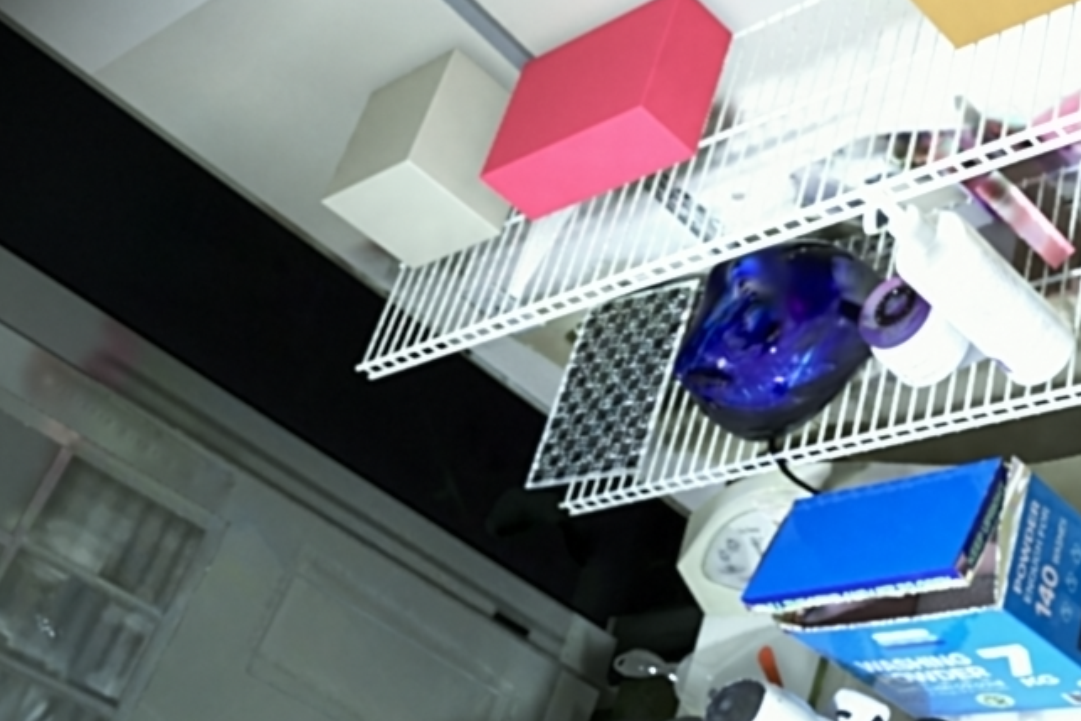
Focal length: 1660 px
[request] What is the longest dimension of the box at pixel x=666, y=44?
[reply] 1.0 feet.
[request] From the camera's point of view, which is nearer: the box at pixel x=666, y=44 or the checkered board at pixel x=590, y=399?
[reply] The box.
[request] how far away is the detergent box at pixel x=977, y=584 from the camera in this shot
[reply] 6.5 feet.
